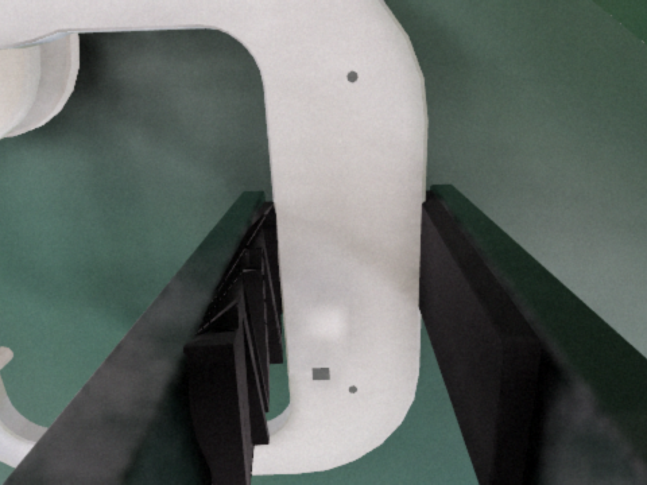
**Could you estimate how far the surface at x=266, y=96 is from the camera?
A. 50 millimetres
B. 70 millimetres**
B.

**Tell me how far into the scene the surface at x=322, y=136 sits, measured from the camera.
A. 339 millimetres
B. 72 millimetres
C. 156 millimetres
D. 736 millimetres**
B.

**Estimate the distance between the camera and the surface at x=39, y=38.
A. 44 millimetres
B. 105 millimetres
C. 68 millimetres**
C.

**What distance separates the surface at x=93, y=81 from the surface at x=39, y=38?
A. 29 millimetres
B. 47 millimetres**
B.

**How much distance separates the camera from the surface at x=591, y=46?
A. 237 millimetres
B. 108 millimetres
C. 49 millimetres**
B.

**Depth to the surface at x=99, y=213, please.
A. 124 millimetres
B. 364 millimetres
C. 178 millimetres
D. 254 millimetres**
A.

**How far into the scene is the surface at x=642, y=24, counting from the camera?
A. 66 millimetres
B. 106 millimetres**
B.

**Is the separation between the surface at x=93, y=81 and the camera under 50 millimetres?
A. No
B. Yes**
A.

